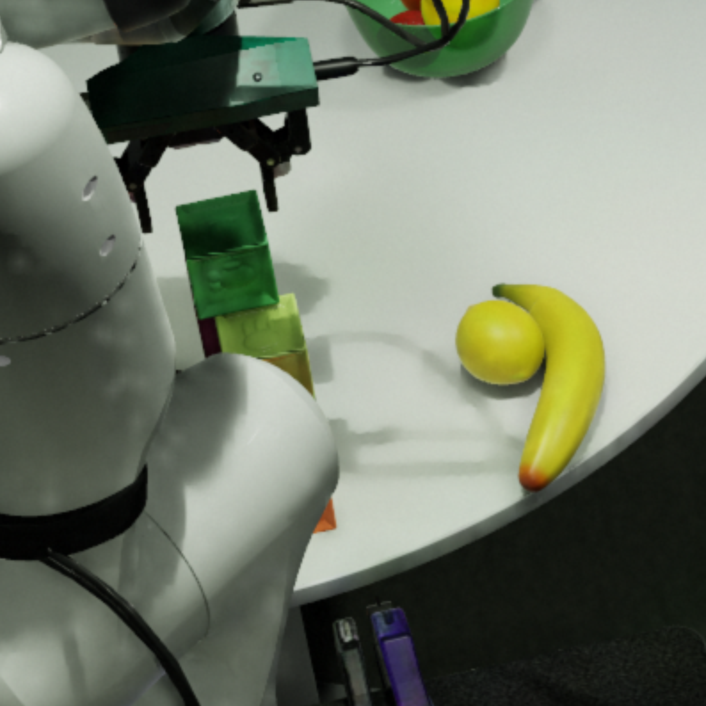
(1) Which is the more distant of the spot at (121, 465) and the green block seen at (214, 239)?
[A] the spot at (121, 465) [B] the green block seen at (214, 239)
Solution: B
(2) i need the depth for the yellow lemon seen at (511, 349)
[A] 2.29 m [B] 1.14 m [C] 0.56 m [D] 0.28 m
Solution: A
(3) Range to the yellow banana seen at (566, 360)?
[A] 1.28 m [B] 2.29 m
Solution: B
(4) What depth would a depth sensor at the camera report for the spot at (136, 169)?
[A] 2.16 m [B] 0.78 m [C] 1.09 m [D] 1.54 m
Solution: A
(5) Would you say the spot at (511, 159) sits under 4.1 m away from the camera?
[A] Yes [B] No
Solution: A
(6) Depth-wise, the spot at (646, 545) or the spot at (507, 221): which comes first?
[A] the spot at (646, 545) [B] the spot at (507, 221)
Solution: B
